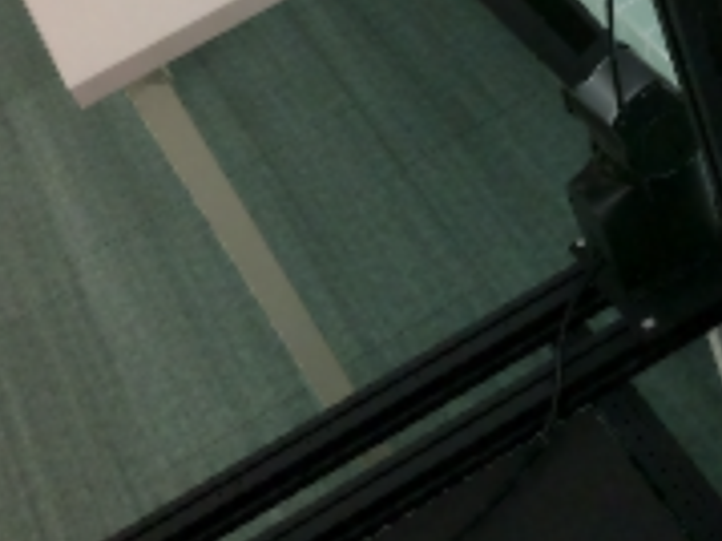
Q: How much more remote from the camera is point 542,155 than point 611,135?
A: Relative to the camera, point 542,155 is deeper than point 611,135 by 4.5 ft.
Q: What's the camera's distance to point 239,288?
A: The z-distance from the camera to point 239,288 is 8.3 ft.
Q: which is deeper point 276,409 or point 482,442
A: As for point 276,409 and point 482,442, the farther away is point 276,409.
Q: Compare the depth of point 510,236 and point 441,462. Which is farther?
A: Looking at point 510,236 and point 441,462, the one further back is point 510,236.
